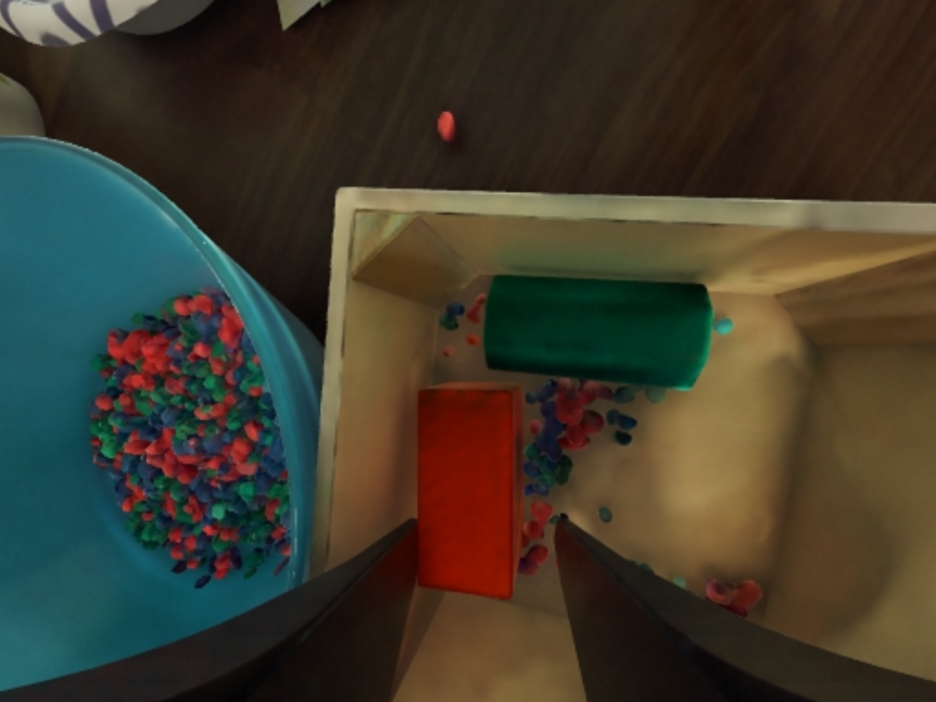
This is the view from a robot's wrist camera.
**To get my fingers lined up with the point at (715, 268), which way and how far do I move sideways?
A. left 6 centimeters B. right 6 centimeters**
B. right 6 centimeters

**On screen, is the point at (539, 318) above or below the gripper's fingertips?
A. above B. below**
A. above

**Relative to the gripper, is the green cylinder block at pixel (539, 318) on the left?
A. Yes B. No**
B. No

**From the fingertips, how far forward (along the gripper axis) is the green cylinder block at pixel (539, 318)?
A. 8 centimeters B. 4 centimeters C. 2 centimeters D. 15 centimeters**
C. 2 centimeters

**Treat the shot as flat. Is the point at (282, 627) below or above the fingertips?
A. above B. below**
B. below

